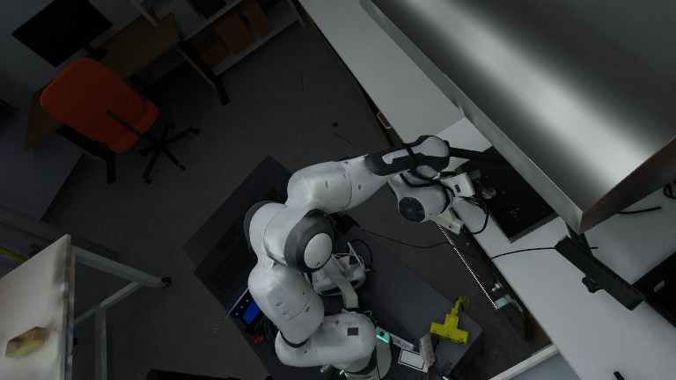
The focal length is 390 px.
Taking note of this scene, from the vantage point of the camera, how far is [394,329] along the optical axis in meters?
1.262

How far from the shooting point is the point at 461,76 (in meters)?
0.656

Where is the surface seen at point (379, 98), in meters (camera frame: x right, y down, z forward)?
(0.170, -0.374, 1.595)

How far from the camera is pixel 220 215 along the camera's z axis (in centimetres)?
183.3

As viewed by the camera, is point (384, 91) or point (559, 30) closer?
point (559, 30)

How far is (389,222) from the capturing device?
2.307 metres

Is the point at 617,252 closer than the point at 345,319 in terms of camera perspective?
No

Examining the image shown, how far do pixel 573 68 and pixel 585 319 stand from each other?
72.8 centimetres

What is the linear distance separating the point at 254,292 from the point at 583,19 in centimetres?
68.5

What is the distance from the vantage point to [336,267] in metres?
1.326

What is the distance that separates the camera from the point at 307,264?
0.714 meters

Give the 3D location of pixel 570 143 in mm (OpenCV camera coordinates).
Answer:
(303, -60, 510)

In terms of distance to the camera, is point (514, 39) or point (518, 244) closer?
point (514, 39)

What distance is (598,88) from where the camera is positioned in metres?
0.489

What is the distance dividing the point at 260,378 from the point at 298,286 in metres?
1.658

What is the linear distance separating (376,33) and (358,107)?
1058mm

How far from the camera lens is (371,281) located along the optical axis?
4.543 ft

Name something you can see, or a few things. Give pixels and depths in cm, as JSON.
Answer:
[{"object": "yellow power splitter", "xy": [462, 336], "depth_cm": 115.4}]
